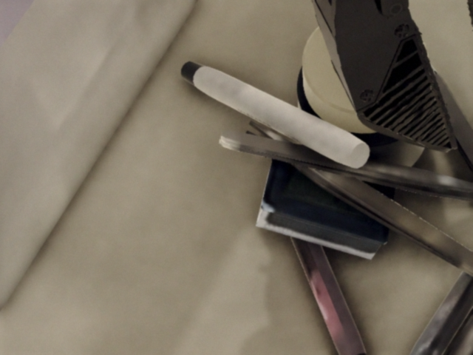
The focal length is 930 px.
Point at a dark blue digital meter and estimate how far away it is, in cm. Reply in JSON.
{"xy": [311, 205], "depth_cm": 35.3}
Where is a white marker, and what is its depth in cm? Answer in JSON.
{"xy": [304, 122], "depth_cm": 34.8}
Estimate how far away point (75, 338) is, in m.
0.368
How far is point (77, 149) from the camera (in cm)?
38.4
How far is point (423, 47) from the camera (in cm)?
27.6
